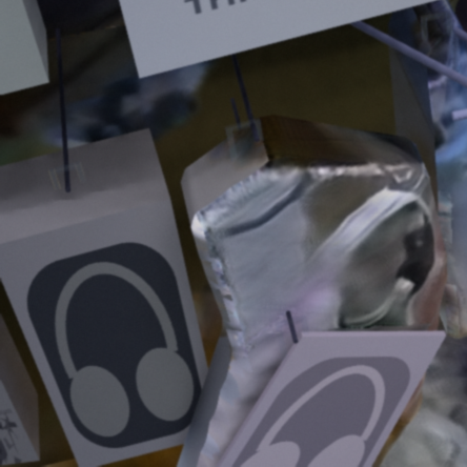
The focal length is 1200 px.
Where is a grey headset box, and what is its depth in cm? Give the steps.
Pixel: (82, 252)
Edges: (19, 323), (188, 280)
Size in the image = √((188 - 19)² + (323 - 280)²) = 174 px
Physical size ≈ 10.0 cm
Depth = focal length · physical size / size in the image = 1200 · 10.0 / 174 = 69.0 cm
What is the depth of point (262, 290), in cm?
68.0
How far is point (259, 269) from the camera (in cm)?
67.2
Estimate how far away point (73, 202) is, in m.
0.678
